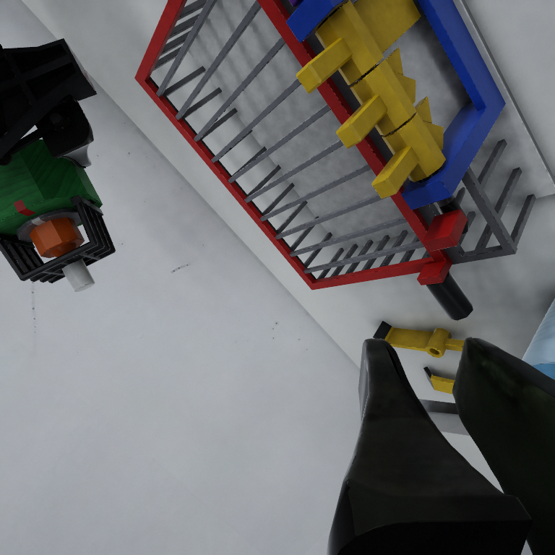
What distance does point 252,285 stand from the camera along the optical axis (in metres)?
0.509

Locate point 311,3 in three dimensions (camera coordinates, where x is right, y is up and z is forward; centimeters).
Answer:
(1.3, 10.7, 14.9)

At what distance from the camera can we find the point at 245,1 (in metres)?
0.263

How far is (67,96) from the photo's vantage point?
19.3 centimetres

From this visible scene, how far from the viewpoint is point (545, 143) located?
227 millimetres

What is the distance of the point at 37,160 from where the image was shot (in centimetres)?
22.9

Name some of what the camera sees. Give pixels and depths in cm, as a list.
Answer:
- black slatted bracket (69,261): 24.5 cm
- yellow toothed cylinder (416,153): 17.4 cm

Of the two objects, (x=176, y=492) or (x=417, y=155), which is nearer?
(x=417, y=155)

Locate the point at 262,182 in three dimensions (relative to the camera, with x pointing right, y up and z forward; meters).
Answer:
(-0.013, 0.085, 0.344)

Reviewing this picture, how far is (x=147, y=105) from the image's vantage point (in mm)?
422

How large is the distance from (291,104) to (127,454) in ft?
1.228

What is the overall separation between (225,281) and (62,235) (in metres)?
0.257

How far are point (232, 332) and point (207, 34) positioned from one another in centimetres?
31.8

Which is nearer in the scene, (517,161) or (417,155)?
(417,155)

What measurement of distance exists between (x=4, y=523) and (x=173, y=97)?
1.398 feet

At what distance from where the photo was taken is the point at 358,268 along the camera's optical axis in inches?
16.14

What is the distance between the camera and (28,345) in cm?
37.1

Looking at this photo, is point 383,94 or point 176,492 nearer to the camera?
point 383,94
